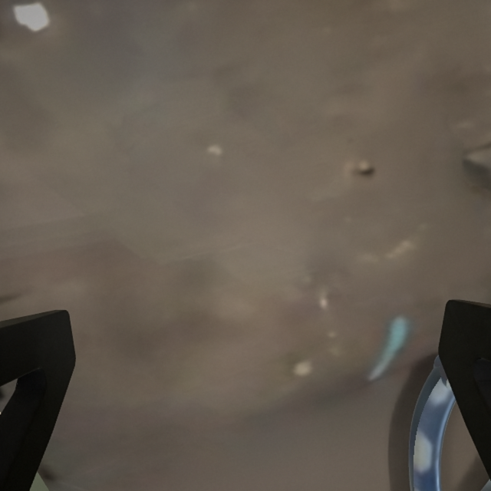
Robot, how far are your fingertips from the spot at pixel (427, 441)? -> 14.2 centimetres.
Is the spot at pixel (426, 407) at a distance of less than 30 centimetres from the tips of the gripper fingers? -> Yes.
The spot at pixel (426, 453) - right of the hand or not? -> Yes.
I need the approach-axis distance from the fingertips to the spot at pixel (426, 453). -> 6.7 centimetres.
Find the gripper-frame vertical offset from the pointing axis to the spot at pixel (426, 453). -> Down 10.3 centimetres.
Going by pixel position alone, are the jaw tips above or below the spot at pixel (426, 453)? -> Above.
